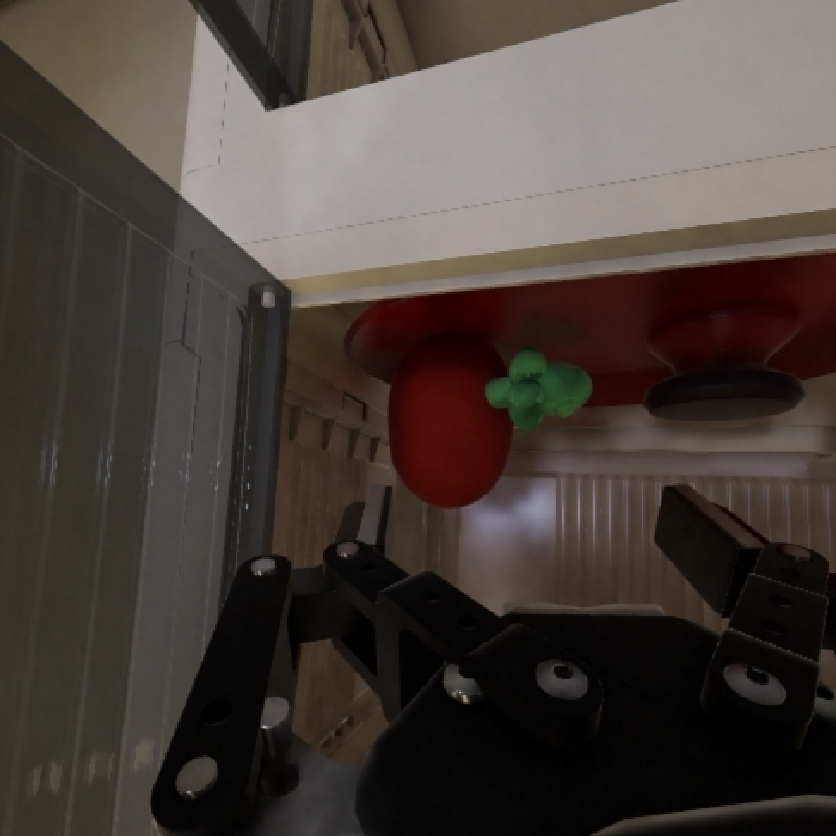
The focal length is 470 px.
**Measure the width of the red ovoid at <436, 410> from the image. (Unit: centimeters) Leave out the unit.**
9.7

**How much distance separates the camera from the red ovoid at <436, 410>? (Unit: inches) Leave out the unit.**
9.8

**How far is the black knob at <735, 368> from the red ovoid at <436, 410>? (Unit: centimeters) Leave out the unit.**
14.1

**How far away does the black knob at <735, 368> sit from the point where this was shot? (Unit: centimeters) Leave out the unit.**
21.9

